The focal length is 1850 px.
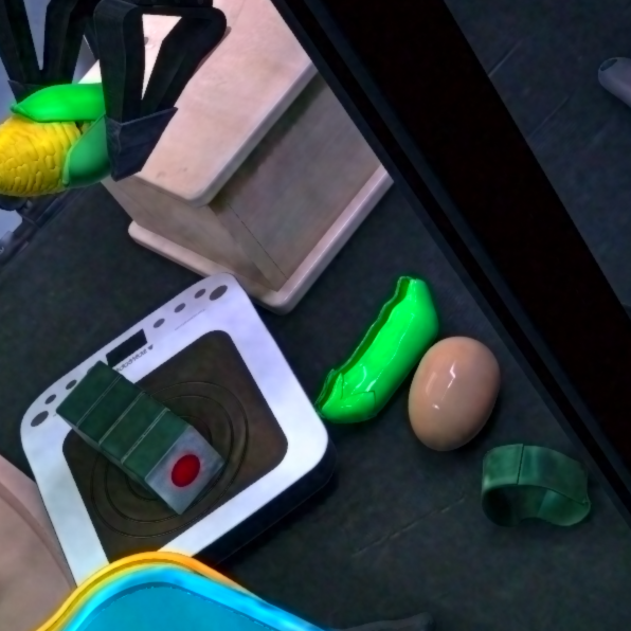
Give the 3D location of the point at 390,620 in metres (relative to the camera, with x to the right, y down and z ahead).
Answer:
(0.036, 0.147, 0.893)

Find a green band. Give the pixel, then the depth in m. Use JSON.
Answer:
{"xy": [518, 488], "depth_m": 0.915}

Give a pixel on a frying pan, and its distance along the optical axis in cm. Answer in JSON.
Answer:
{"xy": [611, 75], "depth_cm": 102.8}

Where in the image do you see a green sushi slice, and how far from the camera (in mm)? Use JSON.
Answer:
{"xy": [121, 397], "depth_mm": 977}

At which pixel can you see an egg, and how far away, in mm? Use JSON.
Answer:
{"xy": [466, 376], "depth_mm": 923}

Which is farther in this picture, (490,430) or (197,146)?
(197,146)

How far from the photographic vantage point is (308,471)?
940 millimetres

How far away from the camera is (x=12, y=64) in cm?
80.7

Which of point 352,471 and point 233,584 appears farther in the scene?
point 352,471

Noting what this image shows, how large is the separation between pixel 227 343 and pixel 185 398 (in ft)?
0.13

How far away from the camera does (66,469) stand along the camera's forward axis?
1019 mm

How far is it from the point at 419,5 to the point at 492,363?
62.2 centimetres

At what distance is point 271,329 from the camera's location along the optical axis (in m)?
1.06

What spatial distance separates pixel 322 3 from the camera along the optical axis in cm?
30.8

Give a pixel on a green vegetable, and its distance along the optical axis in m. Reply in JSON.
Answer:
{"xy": [358, 403], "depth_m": 0.966}

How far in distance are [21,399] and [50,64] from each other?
346 mm

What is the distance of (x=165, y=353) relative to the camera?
1.04m

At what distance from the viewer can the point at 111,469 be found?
1003 mm

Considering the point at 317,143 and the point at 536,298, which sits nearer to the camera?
the point at 536,298

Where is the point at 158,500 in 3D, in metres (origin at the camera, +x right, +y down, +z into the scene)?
(-0.083, 0.097, 0.974)

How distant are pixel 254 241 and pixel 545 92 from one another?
0.19 m

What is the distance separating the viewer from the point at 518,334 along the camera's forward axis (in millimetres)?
392
